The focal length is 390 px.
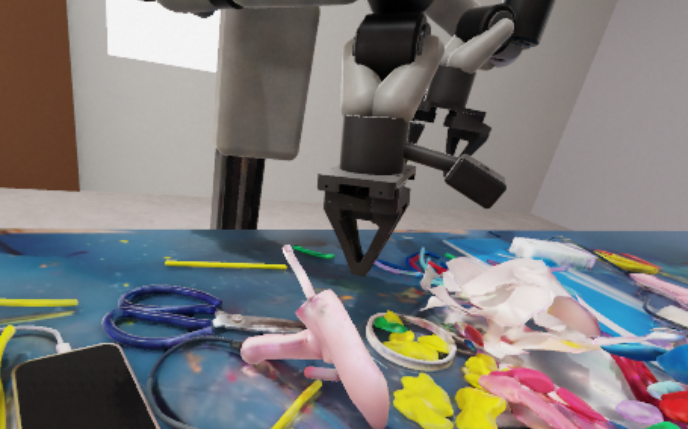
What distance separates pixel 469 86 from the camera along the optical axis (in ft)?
1.869

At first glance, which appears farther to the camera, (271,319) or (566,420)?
(271,319)

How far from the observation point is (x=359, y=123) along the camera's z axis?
0.331 meters

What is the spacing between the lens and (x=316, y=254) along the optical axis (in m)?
0.571

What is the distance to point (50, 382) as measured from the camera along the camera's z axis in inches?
9.21

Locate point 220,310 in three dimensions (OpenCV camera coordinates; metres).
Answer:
(-0.129, 0.099, 0.378)

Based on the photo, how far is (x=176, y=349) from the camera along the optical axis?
0.311 metres

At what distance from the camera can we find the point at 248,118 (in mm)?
742

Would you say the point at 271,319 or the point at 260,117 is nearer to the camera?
the point at 271,319

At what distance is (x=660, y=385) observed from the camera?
12.43 inches

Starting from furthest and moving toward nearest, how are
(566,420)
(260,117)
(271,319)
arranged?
(260,117), (271,319), (566,420)

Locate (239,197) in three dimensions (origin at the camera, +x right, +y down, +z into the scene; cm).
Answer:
(-25.3, -3.5, 90.4)

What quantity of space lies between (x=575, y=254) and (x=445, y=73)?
1.367ft

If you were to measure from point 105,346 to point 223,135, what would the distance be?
52.1cm

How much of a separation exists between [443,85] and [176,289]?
0.428 m

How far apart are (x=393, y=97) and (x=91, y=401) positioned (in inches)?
12.23

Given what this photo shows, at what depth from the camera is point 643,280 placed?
2.320 ft

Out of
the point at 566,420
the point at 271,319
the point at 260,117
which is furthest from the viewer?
the point at 260,117

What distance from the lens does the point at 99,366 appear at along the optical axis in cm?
25.8

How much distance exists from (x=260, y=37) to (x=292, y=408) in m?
0.632

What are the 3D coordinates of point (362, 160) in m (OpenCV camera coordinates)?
(0.011, -0.042, 0.336)

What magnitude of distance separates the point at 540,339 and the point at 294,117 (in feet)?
1.904
